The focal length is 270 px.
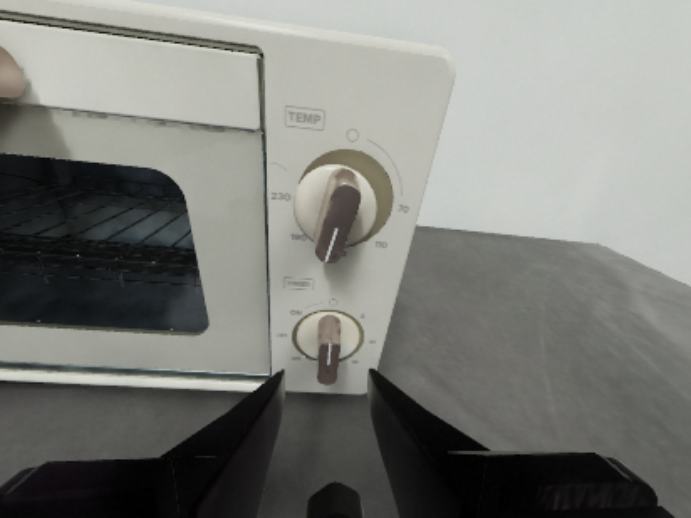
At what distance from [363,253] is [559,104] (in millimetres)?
596

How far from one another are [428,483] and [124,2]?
0.155m

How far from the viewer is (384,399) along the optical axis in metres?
0.093

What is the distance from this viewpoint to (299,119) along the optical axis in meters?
0.095

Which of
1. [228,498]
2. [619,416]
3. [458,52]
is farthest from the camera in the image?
[458,52]

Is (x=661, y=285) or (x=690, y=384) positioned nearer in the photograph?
(x=690, y=384)

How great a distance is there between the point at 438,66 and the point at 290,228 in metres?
0.076

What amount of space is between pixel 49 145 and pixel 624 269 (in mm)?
750

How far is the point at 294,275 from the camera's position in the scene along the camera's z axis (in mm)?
124

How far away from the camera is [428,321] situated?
29.5 centimetres

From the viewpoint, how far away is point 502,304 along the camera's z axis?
347 millimetres

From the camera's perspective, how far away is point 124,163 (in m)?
0.099

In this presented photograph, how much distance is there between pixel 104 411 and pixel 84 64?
7.62 inches

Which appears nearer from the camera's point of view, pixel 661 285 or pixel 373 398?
pixel 373 398

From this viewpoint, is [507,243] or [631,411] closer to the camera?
[631,411]

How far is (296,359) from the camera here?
0.150 metres

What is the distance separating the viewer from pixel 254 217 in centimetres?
11.2

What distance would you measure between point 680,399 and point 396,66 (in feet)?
1.205

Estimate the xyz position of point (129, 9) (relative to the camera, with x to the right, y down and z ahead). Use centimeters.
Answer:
(-6.3, -7.3, 7.8)

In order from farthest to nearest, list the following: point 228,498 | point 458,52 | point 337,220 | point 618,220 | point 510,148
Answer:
point 618,220 → point 510,148 → point 458,52 → point 337,220 → point 228,498

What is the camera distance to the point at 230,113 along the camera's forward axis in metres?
0.093

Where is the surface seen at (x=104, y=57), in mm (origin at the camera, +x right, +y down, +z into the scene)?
(-76, -63, 84)

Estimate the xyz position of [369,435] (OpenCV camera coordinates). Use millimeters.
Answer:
(15, 119, 174)
